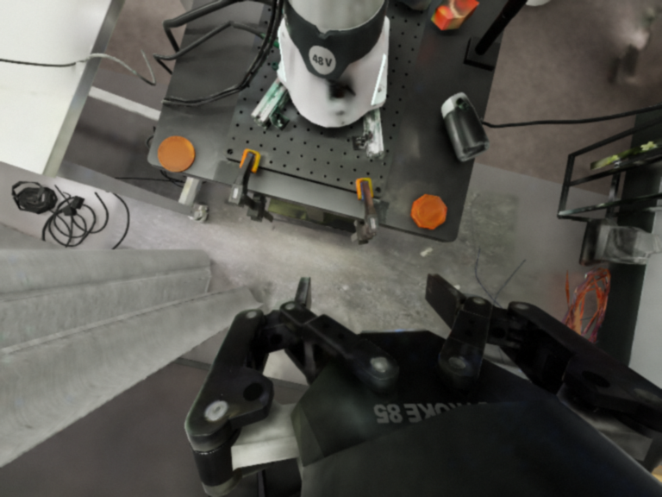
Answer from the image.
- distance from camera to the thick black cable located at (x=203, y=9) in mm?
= 371
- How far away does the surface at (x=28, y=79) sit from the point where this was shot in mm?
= 507
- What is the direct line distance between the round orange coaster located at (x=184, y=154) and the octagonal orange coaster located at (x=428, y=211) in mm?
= 467
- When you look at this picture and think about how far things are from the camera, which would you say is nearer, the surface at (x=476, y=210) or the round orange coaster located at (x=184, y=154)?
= round orange coaster located at (x=184, y=154)
